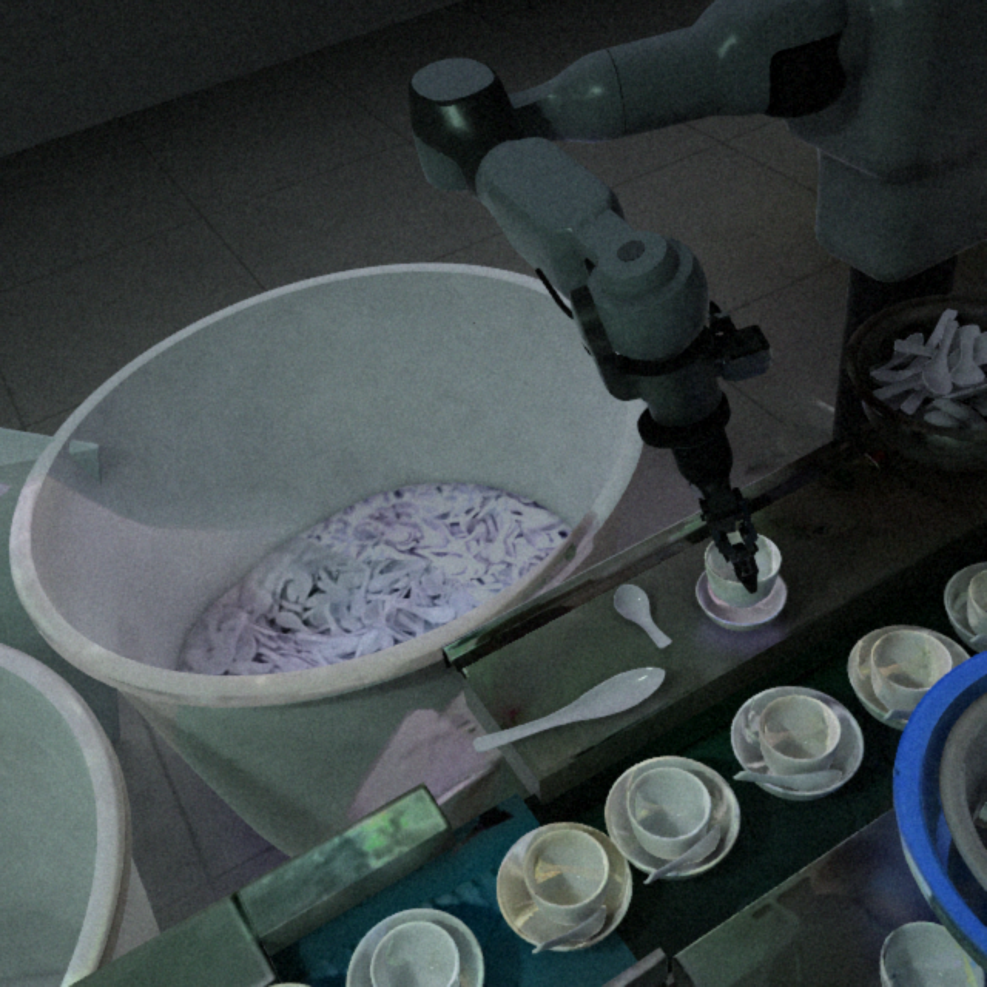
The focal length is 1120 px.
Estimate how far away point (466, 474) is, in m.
2.245
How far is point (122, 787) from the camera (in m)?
1.282
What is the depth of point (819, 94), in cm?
111.3
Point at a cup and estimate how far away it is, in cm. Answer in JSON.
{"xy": [663, 833], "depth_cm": 98.4}
